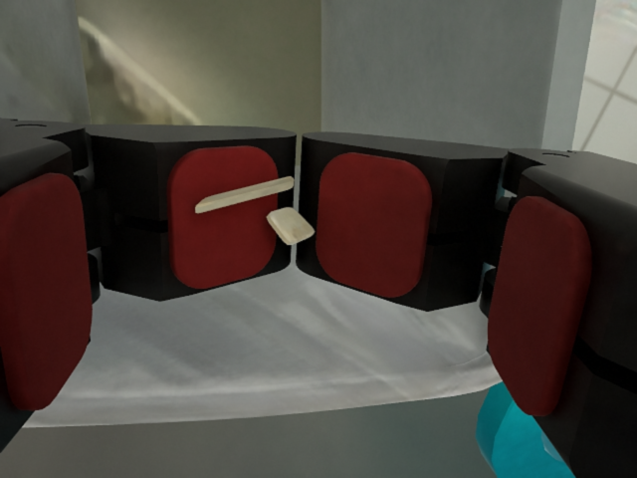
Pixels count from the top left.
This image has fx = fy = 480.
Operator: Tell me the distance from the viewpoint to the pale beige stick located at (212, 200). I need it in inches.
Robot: 4.3 inches
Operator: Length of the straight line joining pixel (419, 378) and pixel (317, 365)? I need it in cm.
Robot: 5.6 centimetres
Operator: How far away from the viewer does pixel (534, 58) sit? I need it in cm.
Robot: 22.2 centimetres
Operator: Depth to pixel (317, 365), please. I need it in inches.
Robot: 10.3 inches
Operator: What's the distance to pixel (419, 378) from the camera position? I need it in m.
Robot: 0.263 metres
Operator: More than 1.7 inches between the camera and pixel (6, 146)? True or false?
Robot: True
